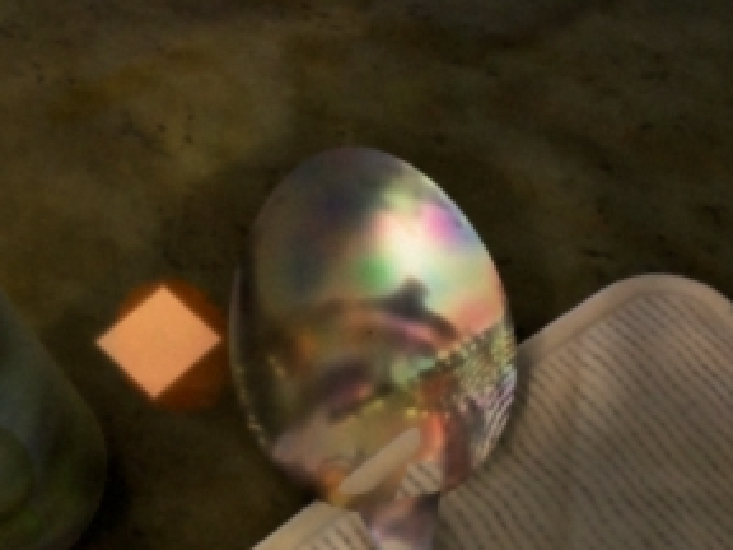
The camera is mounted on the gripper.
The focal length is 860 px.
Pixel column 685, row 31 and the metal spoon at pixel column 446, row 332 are 14.6 cm apart.
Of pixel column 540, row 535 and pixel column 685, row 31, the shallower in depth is pixel column 540, row 535.
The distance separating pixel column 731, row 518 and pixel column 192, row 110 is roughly 18.8 cm.
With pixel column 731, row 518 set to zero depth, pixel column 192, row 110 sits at 7.4 cm.
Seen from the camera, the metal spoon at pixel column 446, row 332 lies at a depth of 21.3 cm.
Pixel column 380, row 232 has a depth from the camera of 21.9 cm.
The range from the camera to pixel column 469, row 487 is 19.7 cm.
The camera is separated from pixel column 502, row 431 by 20.5 cm.
